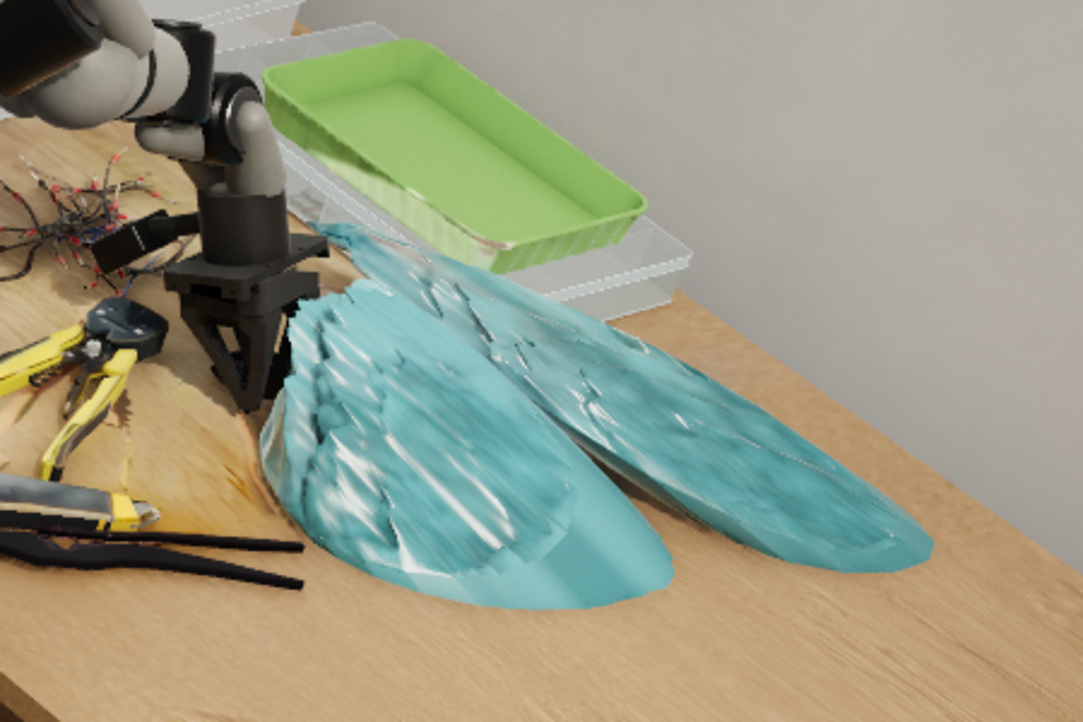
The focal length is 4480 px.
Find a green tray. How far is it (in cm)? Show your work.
Pixel: (391, 128)
Edge pixels: (309, 57), (582, 252)
Apparent size = √((582 − 309)² + (252 − 57)²) = 335 px
Physical size ≈ 24.9 cm
Depth = focal length × physical size ÷ apparent size = 4480 × 24.9 ÷ 335 = 333.0 cm
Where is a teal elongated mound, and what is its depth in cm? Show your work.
Pixel: (624, 388)
Edge pixels: (326, 224), (903, 570)
Apparent size = √((903 − 326)² + (570 − 224)²) = 673 px
Physical size ≈ 44.7 cm
Depth = focal length × physical size ÷ apparent size = 4480 × 44.7 ÷ 673 = 297.6 cm
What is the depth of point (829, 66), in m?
3.134
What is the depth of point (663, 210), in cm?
326.1
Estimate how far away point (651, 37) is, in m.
3.229
